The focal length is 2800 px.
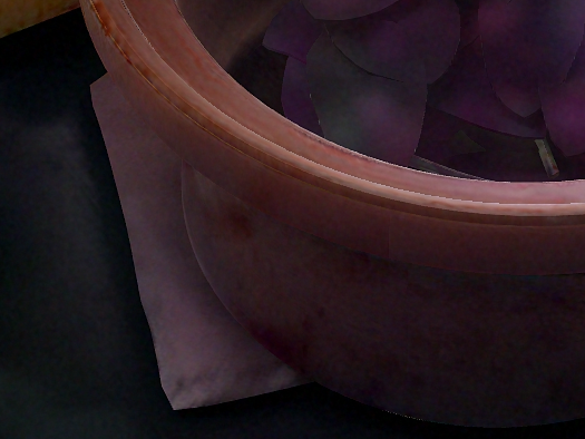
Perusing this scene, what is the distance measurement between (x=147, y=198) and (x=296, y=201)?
0.181 meters

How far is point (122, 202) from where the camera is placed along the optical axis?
93.4 cm

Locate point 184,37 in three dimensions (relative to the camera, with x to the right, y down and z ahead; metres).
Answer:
(-0.031, -0.052, 0.796)

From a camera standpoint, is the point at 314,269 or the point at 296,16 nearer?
the point at 314,269

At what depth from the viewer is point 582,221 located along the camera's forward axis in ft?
2.436

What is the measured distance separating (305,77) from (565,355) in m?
0.146

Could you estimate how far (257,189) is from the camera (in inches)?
30.19

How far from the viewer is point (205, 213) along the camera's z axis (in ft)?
2.909

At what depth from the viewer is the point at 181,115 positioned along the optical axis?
2.526 feet

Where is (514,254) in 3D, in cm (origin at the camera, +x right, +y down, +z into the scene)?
(6.0, 0.9, 75.2)

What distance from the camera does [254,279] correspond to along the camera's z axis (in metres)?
0.869

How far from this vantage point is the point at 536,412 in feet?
2.818

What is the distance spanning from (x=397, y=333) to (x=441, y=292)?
0.113ft

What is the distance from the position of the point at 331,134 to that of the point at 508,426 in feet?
0.346

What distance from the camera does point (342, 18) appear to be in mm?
879

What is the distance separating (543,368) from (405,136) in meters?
0.082

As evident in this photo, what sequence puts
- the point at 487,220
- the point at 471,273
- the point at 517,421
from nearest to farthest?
the point at 487,220
the point at 471,273
the point at 517,421

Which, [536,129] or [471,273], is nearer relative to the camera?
[471,273]

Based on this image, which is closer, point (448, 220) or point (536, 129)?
point (448, 220)

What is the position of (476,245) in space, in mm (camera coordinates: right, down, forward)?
(49, 7, 750)

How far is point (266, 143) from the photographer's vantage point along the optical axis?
76.1 cm

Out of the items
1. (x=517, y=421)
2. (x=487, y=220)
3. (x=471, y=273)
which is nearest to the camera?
(x=487, y=220)
